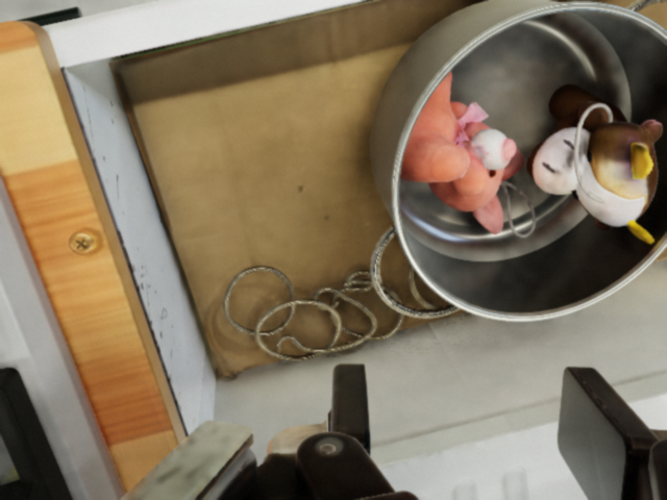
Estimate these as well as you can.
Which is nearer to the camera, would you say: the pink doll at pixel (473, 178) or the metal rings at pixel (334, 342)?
The pink doll
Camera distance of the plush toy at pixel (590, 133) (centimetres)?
26.5 cm
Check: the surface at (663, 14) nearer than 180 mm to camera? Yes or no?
No
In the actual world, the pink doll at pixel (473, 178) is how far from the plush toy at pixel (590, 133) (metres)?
0.052 m
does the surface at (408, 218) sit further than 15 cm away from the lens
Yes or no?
Yes
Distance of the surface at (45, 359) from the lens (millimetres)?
196 mm
